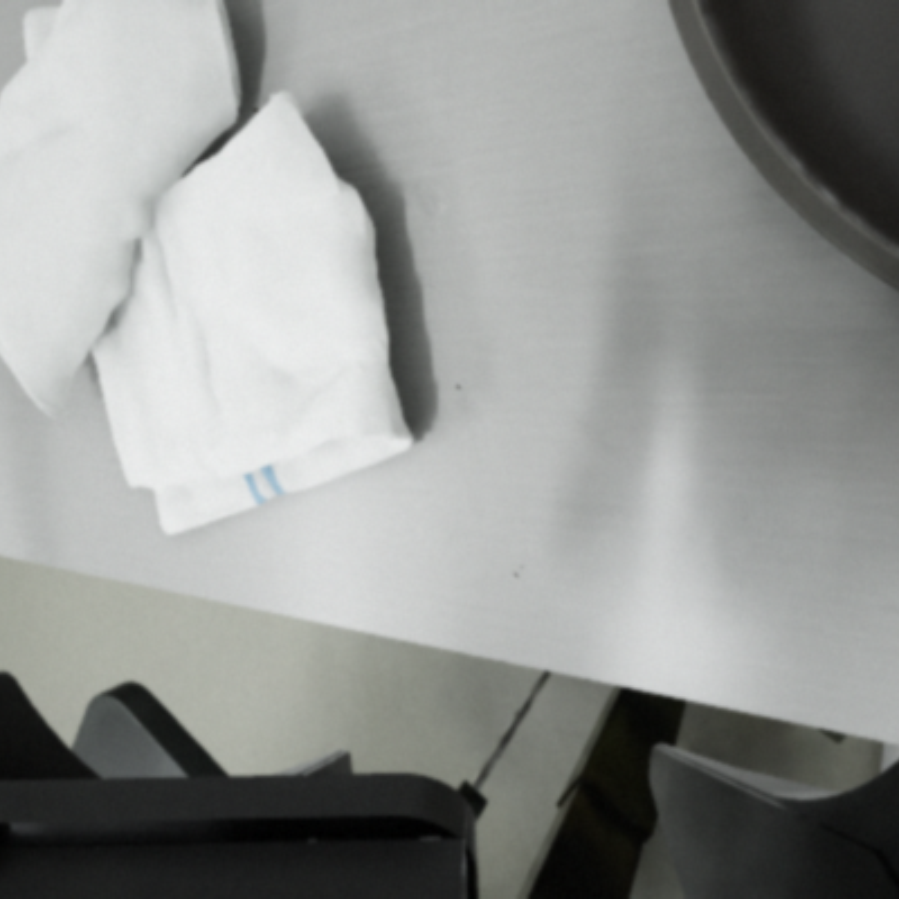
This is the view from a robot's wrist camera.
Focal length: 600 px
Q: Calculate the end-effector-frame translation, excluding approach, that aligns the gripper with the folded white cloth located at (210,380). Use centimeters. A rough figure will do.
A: 14 left, 5 up
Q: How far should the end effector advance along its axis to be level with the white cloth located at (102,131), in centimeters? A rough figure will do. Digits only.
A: 18
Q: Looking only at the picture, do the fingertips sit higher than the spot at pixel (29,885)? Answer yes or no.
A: yes
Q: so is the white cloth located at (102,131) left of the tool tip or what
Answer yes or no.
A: yes
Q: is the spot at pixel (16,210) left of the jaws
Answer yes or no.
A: yes
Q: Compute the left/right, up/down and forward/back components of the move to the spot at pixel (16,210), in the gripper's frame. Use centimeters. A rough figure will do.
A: 21 left, 13 up, 18 forward
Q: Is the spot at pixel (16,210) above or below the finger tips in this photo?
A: above
